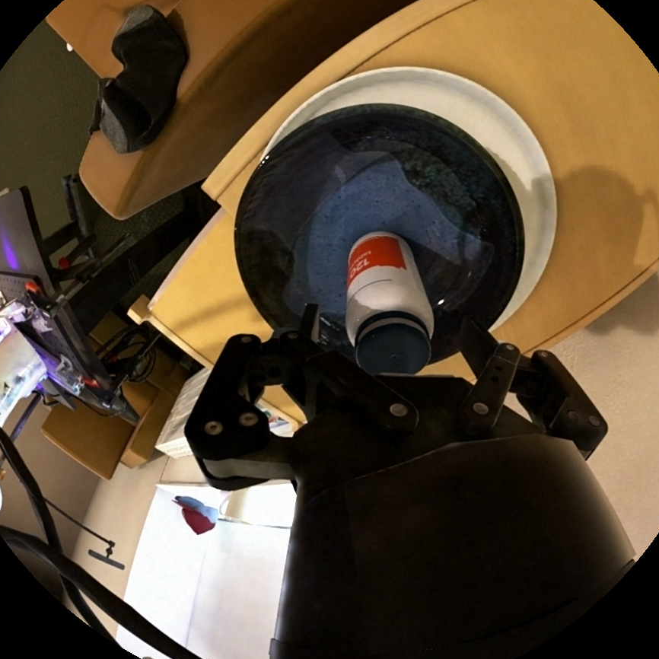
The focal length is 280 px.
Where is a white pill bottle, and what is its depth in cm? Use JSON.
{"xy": [386, 304], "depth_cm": 13.7}
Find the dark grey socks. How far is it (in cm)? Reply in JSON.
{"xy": [129, 126], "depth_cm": 17.8}
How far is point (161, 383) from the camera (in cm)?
127.2
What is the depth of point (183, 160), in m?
0.314
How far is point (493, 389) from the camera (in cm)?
7.5
